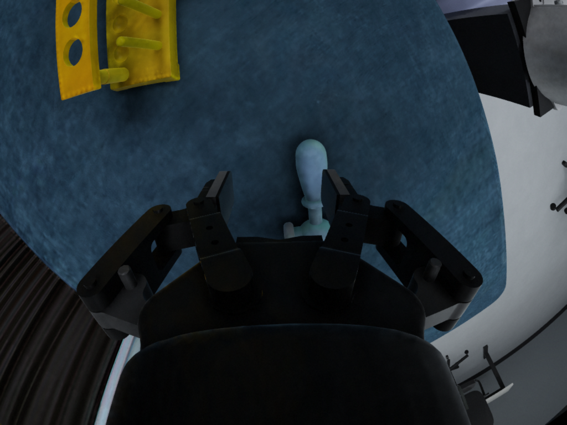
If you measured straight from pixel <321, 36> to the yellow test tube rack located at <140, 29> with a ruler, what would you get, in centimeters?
17.2 centimeters.
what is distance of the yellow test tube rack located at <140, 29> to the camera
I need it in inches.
6.7 inches.
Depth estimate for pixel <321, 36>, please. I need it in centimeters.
19.8 centimeters.
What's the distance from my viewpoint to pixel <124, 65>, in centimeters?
18.5 centimeters.
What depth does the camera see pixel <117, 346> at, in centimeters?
42.4 centimeters.
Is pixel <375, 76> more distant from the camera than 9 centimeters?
Yep.
